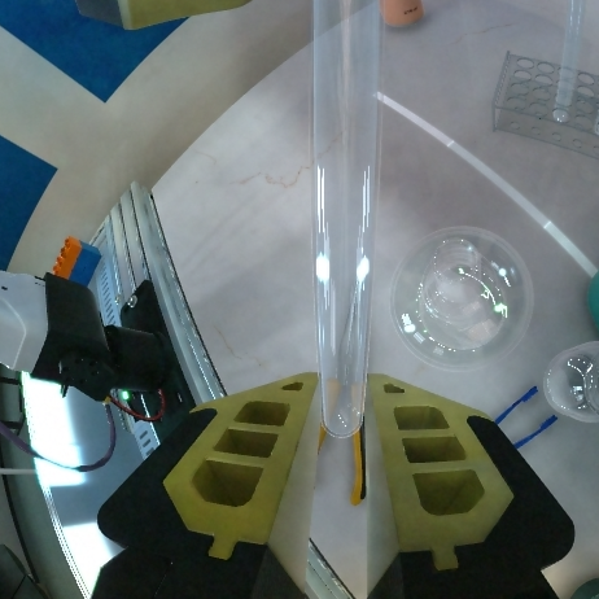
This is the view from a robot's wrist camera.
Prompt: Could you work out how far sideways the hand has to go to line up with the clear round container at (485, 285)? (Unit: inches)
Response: 2.7 inches to the right.

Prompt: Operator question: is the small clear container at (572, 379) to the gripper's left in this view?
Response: No.

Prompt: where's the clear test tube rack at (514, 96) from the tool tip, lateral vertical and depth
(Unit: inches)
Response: 5.1 inches to the right, 3.9 inches up, 7.4 inches forward.

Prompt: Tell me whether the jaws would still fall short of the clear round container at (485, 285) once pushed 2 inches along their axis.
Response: Yes.

